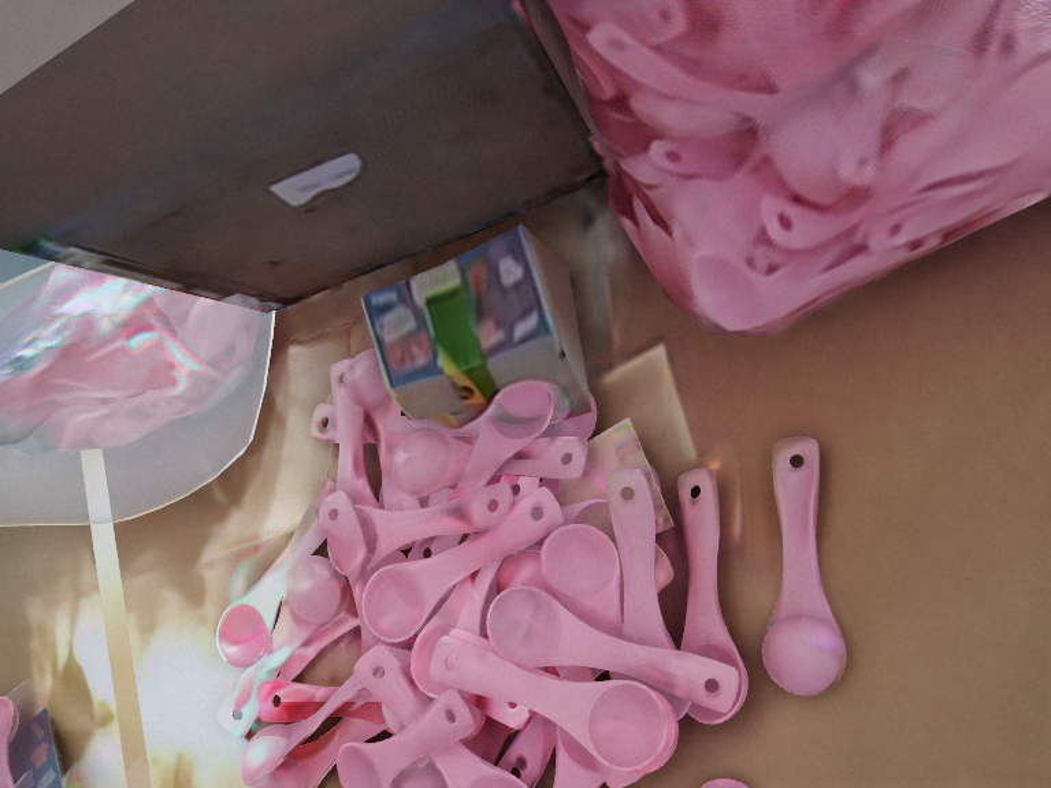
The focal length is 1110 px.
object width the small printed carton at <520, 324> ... 10cm
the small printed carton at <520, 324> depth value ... 52cm
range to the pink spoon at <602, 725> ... 48cm
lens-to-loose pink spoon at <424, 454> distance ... 56cm
